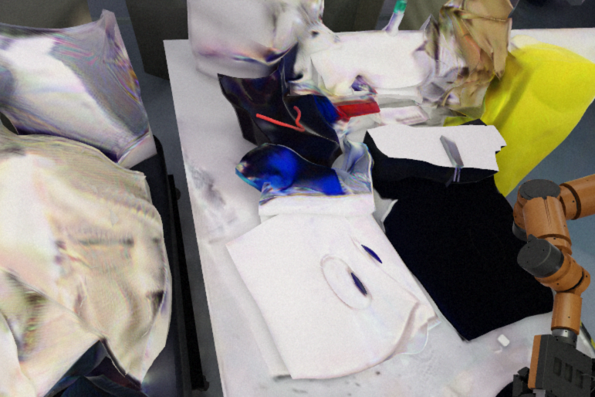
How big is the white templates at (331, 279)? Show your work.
Physical span ≈ 55.0 cm
Opposite edges: (298, 213), (374, 365)
Span in the image = √((374 − 298)² + (365 − 213)²) = 170 px
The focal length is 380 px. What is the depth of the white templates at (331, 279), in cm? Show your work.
Distance = focal length × physical span ÷ span in the image = 380 × 55.0 ÷ 170 = 122.9 cm
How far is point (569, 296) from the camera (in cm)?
84.8
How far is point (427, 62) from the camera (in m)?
1.585
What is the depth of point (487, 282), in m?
1.327
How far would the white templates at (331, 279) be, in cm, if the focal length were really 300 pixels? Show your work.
Distance = focal length × physical span ÷ span in the image = 300 × 55.0 ÷ 170 = 97.1 cm
